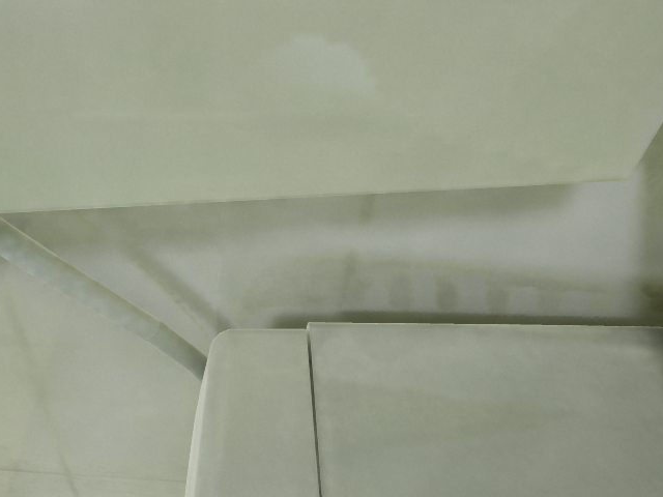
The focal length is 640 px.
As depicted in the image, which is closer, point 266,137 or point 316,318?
point 266,137

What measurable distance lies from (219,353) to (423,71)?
0.333 feet

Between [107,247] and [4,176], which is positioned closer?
[4,176]

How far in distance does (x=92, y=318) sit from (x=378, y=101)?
6.62 inches

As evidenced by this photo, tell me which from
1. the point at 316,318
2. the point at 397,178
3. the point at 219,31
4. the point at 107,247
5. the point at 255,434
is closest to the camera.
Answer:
the point at 219,31

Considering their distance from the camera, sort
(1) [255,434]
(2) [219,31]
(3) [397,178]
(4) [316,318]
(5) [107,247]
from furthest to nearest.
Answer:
(4) [316,318] > (5) [107,247] > (1) [255,434] > (3) [397,178] > (2) [219,31]

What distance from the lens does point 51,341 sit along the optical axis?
227 millimetres

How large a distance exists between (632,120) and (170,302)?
0.515 ft

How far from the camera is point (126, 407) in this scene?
0.853ft

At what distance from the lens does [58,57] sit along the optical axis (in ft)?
0.217

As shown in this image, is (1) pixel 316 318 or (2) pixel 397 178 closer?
(2) pixel 397 178

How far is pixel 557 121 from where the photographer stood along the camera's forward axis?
90mm

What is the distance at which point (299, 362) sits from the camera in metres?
0.159

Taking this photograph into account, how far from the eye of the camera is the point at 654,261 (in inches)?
7.67

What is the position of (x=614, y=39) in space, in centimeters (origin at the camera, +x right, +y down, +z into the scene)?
(3.6, -2.7, 8.2)

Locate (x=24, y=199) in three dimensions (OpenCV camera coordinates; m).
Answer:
(-0.038, -0.006, 0.078)

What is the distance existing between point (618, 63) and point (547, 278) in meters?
0.124

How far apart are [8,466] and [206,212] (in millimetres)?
201

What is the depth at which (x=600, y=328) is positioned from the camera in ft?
0.591

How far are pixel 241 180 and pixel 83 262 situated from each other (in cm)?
13.1

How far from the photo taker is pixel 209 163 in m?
0.081

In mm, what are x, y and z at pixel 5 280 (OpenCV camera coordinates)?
(-104, 10, 203)

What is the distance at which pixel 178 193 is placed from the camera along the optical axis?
8.3cm
